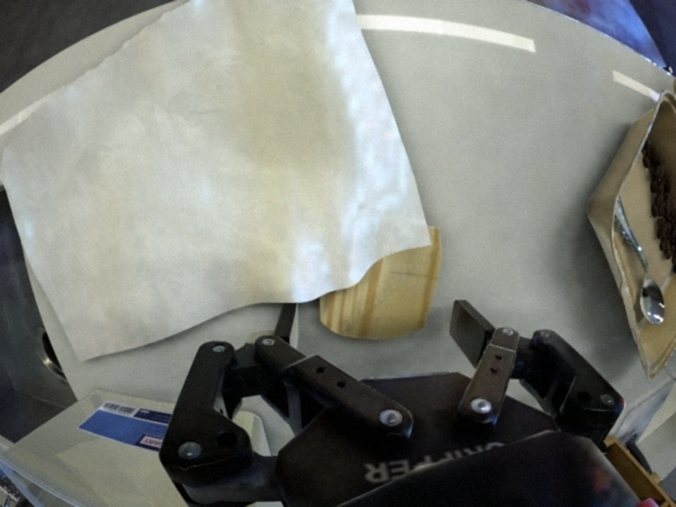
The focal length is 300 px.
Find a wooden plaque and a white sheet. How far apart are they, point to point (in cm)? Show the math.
Wooden plaque: at (395, 291), depth: about 15.9 cm
White sheet: at (246, 120), depth: about 13.7 cm
Offset in the image plane: about 11.6 cm
Depth offset = 15.9 - 13.7 = 2.2 cm
Total distance = sqrt(offset in the image plane^2 + depth offset^2) = sqrt(11.6^2 + 2.2^2) = 11.8 cm
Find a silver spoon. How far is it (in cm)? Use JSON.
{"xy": [650, 312], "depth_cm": 17.9}
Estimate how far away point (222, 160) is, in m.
0.144
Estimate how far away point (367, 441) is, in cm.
6.6
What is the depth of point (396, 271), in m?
0.156
